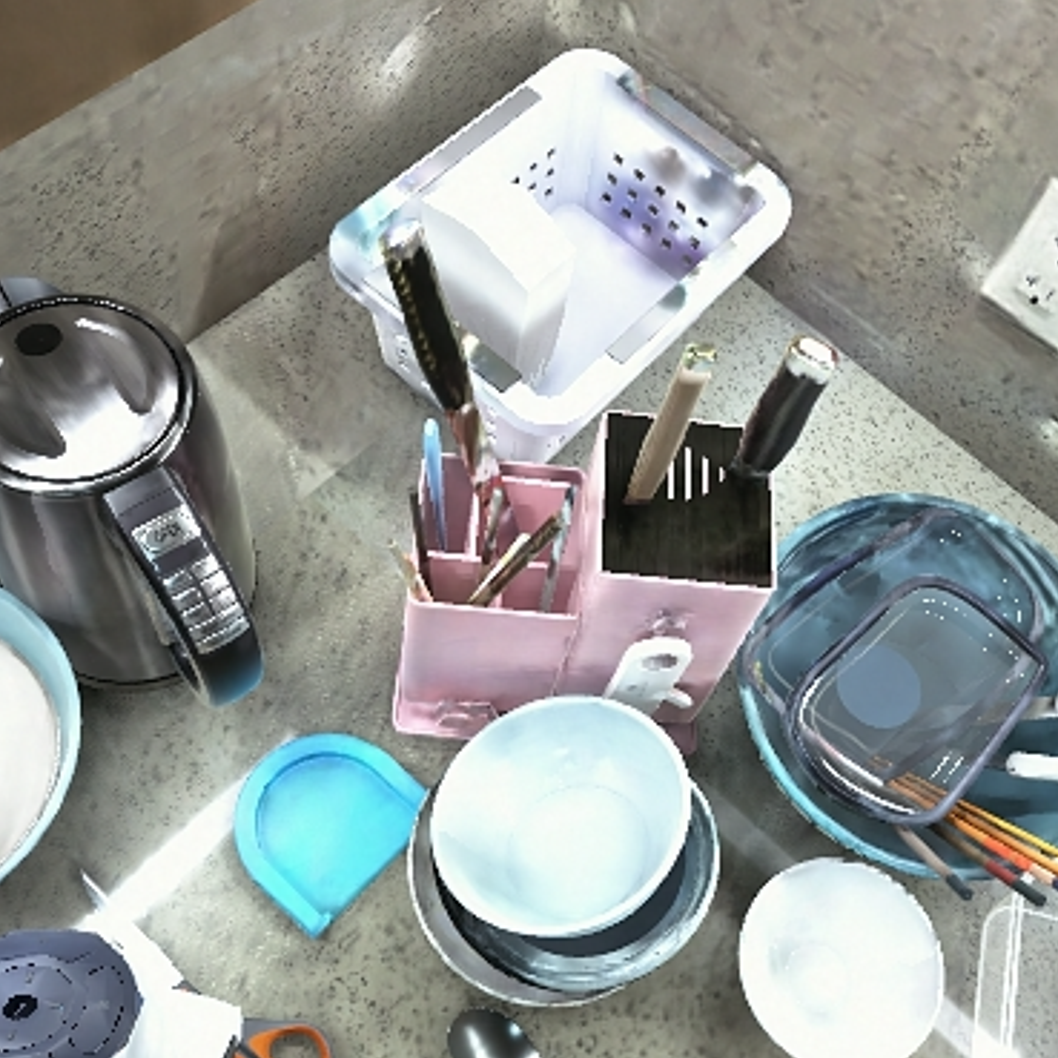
What does the light blue bowl at [586, 798] measure across? 151 mm
Depth-wise, which is further back, the white bowl at [855, 956] or the silver electric kettle at [121, 580]? the white bowl
